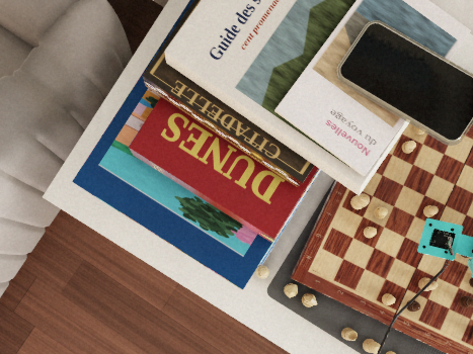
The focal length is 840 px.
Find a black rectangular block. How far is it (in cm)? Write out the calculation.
Pixel: (286, 177)
Opposite edges: (143, 81), (299, 184)
Span in pixels = √((299 - 143)² + (184 - 81)²) = 187 px
True span ≈ 19.9 cm
Distance = focal length × true span / span in pixels = 840 × 19.9 / 187 = 89.4 cm
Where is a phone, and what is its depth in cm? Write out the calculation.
Pixel: (435, 83)
Opposite edges: (394, 114), (432, 50)
Span in pixels = √((432 - 394)² + (114 - 50)²) = 74 px
True span ≈ 7.1 cm
Distance = focal length × true span / span in pixels = 840 × 7.1 / 74 = 80.6 cm
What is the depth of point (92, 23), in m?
1.28
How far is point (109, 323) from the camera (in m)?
1.86
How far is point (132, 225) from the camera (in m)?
1.14
